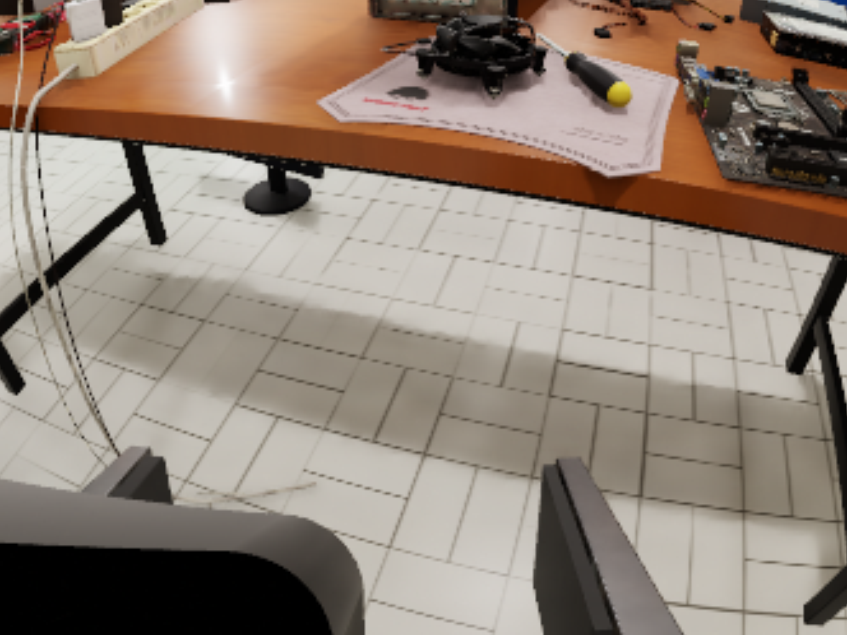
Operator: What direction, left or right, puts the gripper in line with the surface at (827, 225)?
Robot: right
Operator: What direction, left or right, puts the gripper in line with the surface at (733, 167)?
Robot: right
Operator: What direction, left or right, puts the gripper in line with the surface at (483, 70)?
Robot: right
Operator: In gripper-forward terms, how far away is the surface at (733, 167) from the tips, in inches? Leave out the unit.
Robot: 13.1
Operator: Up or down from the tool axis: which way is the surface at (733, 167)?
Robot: up
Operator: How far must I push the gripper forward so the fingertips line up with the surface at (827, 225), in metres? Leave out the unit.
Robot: 0.293
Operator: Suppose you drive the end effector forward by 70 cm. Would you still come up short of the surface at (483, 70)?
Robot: no
